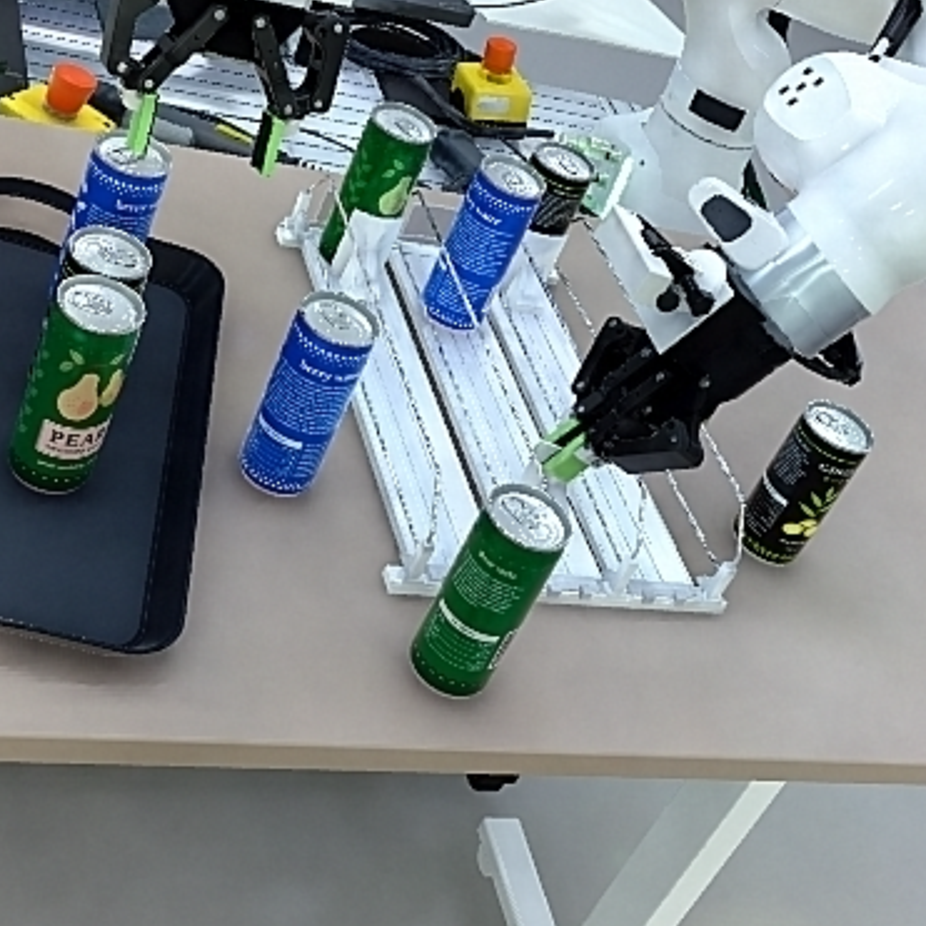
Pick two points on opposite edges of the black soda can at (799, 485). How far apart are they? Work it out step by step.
Actual size ≈ 12.6 cm
Edge pixels: (753, 556), (850, 409)
Size in the image = √((850 − 753)² + (556 − 409)²) = 176 px
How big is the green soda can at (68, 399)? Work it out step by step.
Actual size ≈ 13.6 cm
Edge pixels: (38, 491), (109, 278)
Size in the image = √((109 − 38)² + (491 − 278)²) = 225 px
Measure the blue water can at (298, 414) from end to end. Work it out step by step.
Actual size ≈ 13.7 cm
Edge pixels: (266, 491), (349, 296)
Size in the image = √((349 − 266)² + (491 − 296)²) = 212 px
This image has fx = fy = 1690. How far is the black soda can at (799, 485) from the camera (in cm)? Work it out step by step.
Depth = focal length × actual size / size in the image = 1690 × 12.6 / 176 = 121.0 cm
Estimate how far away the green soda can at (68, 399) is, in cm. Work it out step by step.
Depth = focal length × actual size / size in the image = 1690 × 13.6 / 225 = 102.2 cm
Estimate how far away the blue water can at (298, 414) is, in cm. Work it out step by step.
Depth = focal length × actual size / size in the image = 1690 × 13.7 / 212 = 109.2 cm
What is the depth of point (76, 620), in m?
0.945
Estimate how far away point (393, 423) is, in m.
1.176
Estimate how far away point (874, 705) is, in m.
1.130
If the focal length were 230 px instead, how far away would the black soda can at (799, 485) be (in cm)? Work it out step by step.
Depth = focal length × actual size / size in the image = 230 × 12.6 / 176 = 16.5 cm
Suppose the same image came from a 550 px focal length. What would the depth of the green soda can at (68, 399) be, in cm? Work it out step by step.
Depth = focal length × actual size / size in the image = 550 × 13.6 / 225 = 33.2 cm
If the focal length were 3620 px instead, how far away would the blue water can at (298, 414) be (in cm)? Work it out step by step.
Depth = focal length × actual size / size in the image = 3620 × 13.7 / 212 = 233.9 cm
